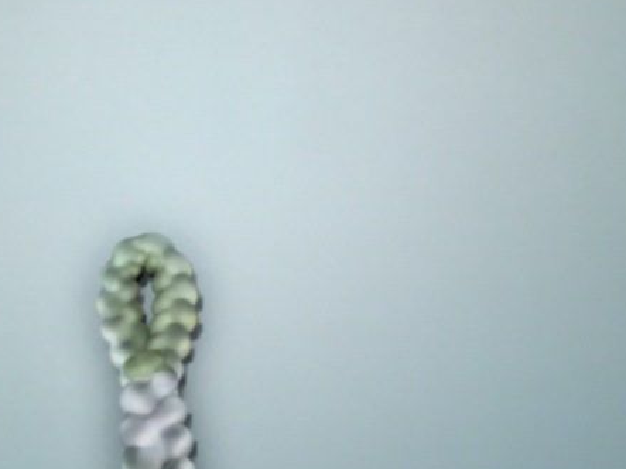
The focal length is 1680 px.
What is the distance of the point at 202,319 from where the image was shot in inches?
5.44

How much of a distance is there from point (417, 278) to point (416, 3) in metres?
0.03

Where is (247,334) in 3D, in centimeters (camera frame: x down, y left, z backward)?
(0.8, 0.5, -13.8)

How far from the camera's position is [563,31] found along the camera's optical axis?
150 millimetres

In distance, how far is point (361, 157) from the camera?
0.14 meters

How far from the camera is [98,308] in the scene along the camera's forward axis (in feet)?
0.44

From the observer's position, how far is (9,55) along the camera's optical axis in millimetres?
146

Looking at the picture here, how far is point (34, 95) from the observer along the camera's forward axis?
14.4 cm

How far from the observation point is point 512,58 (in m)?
0.15

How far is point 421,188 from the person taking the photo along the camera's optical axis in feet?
0.47

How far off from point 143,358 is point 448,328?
26 millimetres

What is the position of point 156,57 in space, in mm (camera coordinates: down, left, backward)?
(-16, 14, -146)

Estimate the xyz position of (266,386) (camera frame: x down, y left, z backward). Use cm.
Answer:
(1.2, 0.4, -13.7)

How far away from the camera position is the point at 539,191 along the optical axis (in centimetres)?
14.4

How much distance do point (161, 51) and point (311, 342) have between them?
1.16 inches

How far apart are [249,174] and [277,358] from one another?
0.054 feet
